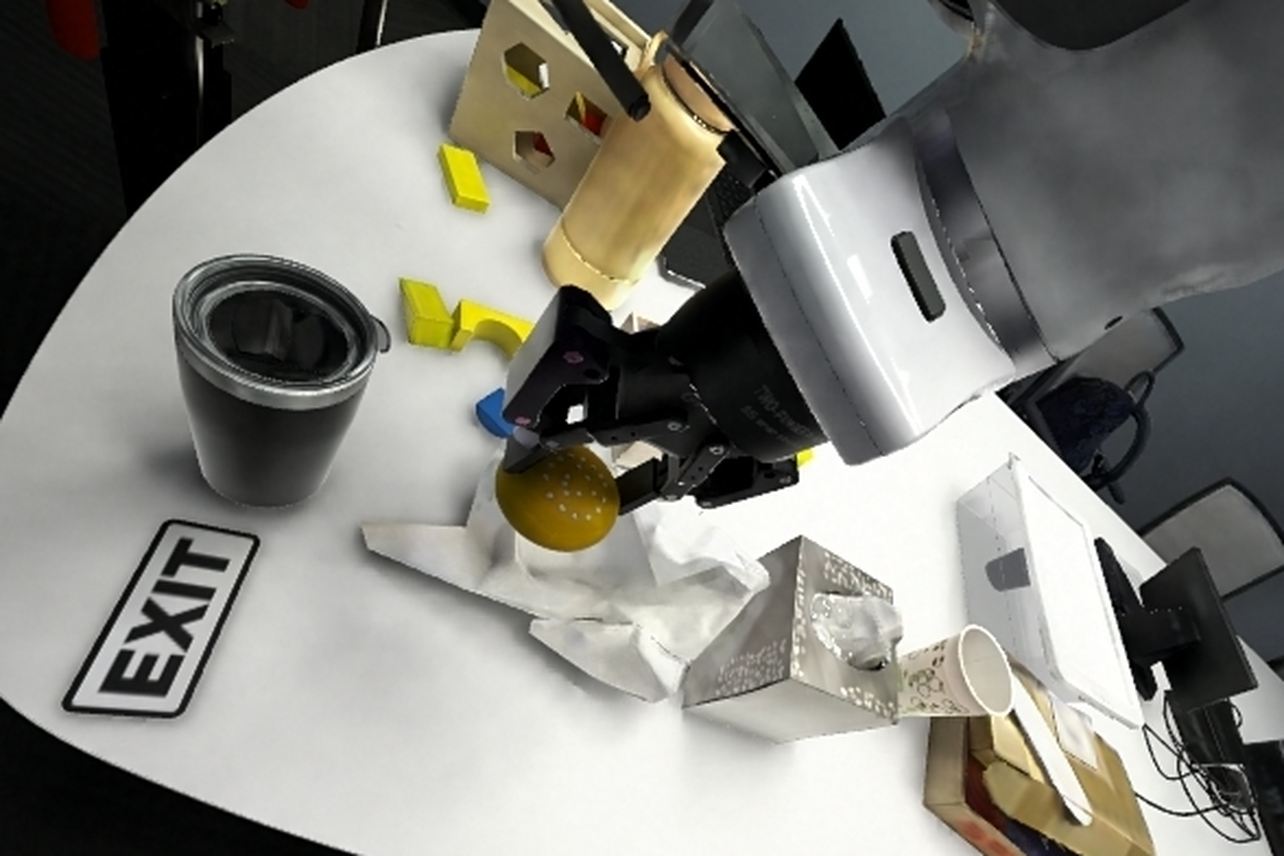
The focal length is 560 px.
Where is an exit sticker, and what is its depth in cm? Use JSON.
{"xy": [169, 612], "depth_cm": 28.9}
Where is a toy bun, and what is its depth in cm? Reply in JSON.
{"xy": [575, 514], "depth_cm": 27.7}
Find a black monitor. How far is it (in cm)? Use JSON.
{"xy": [1175, 619], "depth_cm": 103.1}
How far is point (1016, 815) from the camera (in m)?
0.54
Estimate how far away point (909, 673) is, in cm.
57.9
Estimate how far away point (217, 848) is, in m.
0.77
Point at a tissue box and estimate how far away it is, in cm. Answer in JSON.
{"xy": [789, 632], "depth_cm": 38.8}
